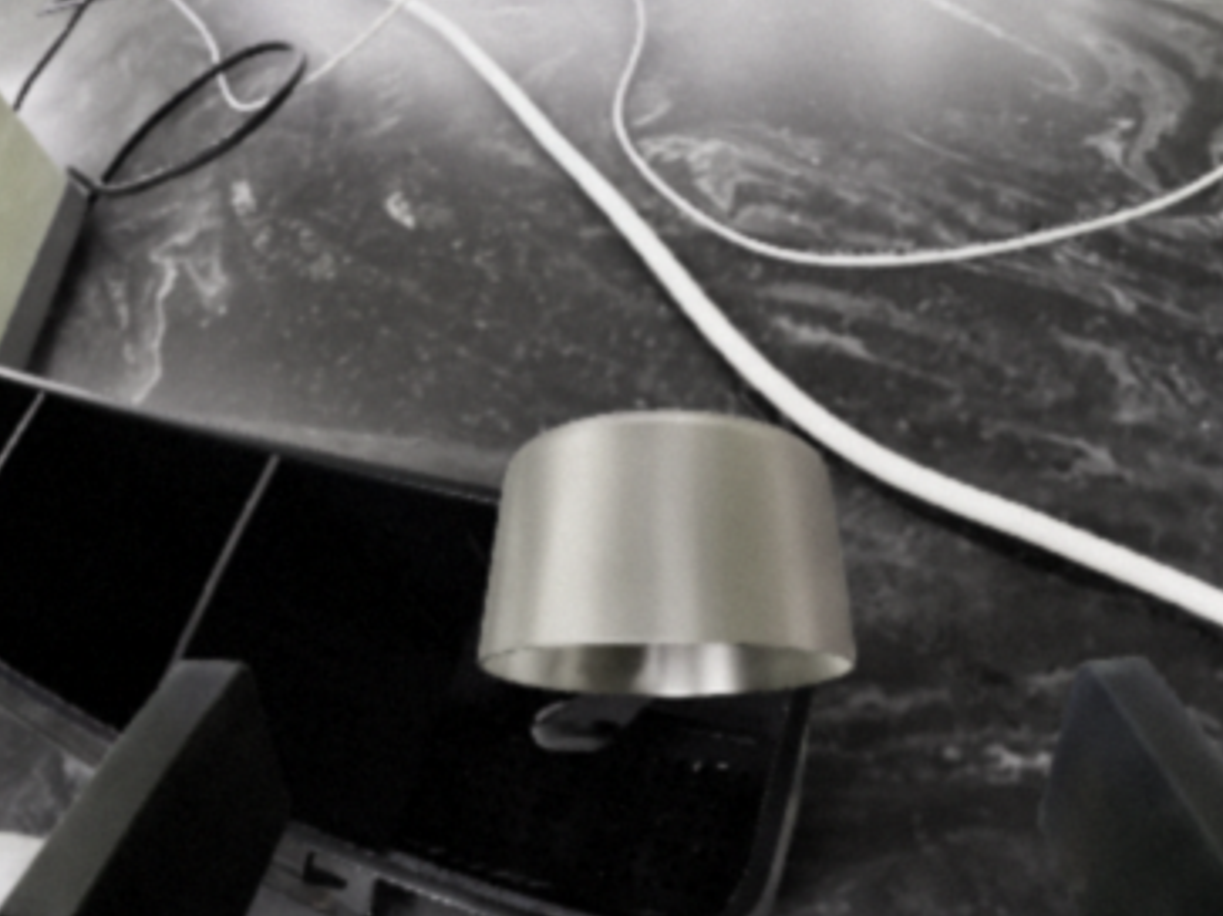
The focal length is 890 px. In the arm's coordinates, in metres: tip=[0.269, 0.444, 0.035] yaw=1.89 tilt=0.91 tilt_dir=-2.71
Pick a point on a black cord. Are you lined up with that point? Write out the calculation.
Black cord: pixel (119, 190)
Spot straight below the gripper: (738, 822)
Gap right in the picture ≈ -0.277 m
Gap up in the picture ≈ 0.257 m
Picture right, in the arm's axes = (cos(yaw), sin(yaw)) = (cos(1.89), sin(1.89)) = (-0.314, 0.949)
Picture up, in the arm's axes = (-sin(yaw), cos(yaw)) = (-0.949, -0.314)
Move = gap right × picture right + gap up × picture up = -0.277 × (-0.314, 0.949) + 0.257 × (-0.949, -0.314) = (-0.157, -0.344) m
Goal = tip + move = (0.269, 0.444) + (-0.157, -0.344) = (0.112, 0.100) m
Distance to move = √((-0.157)² + (-0.344)²) = 0.378 m
Lined up (within 0.02 m)? 0.378 ≥ 0.02, so no
